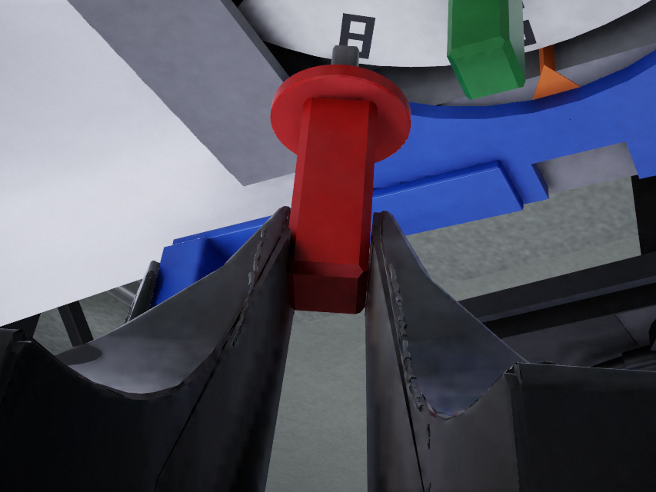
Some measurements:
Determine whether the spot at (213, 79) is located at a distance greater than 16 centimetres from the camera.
Yes
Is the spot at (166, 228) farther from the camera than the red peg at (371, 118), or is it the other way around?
The spot at (166, 228)
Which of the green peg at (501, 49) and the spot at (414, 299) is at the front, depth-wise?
The spot at (414, 299)
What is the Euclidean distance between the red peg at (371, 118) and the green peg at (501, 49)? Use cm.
3.8 centimetres
